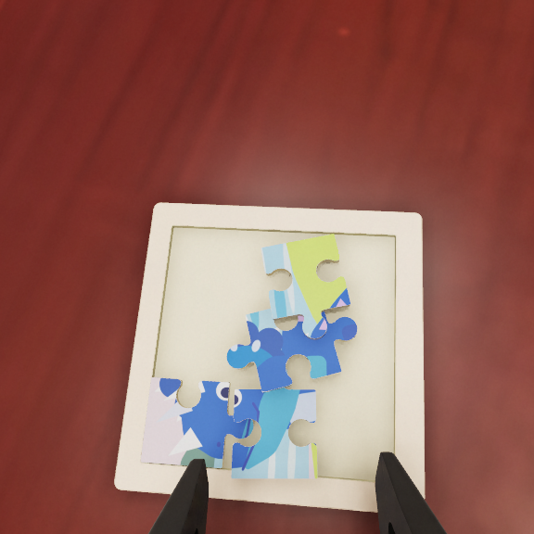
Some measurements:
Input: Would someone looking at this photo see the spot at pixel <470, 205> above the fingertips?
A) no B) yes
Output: B) yes
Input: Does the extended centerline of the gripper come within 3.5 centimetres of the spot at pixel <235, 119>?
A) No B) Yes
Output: A) No
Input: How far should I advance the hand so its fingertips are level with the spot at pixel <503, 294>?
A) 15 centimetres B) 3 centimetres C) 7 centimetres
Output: C) 7 centimetres
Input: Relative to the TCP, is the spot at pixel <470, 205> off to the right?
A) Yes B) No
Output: A) Yes
